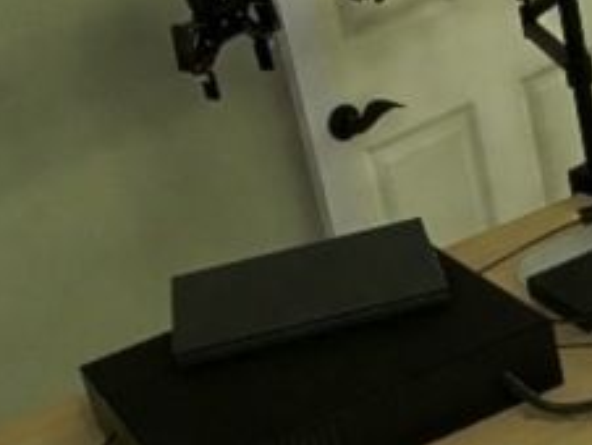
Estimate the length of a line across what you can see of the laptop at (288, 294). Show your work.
True size ~ 33.8 cm
Edge pixels: (173, 322), (437, 258)
Apparent size = sqrt((437 - 173)**2 + (322 - 258)**2) = 272 px
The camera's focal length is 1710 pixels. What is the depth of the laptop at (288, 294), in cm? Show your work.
Distance = focal length * true size / apparent size = 1710 * 33.8 / 272 = 212.5 cm
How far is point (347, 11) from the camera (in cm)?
299.0
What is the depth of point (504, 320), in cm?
198.9
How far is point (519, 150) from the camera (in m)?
3.260
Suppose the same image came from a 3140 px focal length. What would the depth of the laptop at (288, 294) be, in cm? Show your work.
Distance = focal length * true size / apparent size = 3140 * 33.8 / 272 = 390.2 cm
